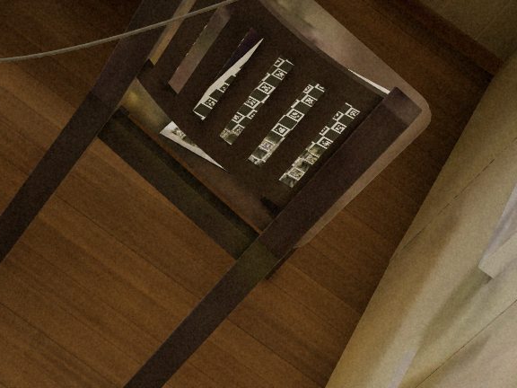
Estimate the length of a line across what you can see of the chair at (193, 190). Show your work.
Actual span ≈ 33.8 cm
Edge pixels: (92, 87), (274, 273)
Apparent span = sqrt((274 - 92)^2 + (273 - 87)^2) = 260 px
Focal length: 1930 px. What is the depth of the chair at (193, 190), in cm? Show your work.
Depth = focal length * actual span / apparent span = 1930 * 33.8 / 260 = 250.9 cm
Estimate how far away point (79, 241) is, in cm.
295.0
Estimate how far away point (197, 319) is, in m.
2.624
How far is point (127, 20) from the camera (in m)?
3.239
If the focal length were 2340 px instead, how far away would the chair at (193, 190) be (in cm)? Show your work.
Depth = focal length * actual span / apparent span = 2340 * 33.8 / 260 = 304.2 cm
